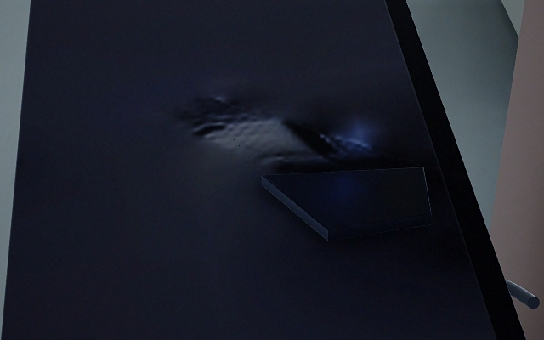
Query: how far away is the spot at [463, 48] from the camera in this shot
Result: 4.6 feet
Query: Estimate how far from the lens the spot at [376, 222] is.
Result: 1.5 feet
Query: Which would the camera see as farther away: the spot at [438, 53] or the spot at [2, 299]?
Result: the spot at [438, 53]
Query: Which one is deeper in the image, the spot at [487, 16] or the spot at [484, 154]?
Result: the spot at [487, 16]
Query: please estimate depth for the spot at [15, 94]
Result: 4.6 feet
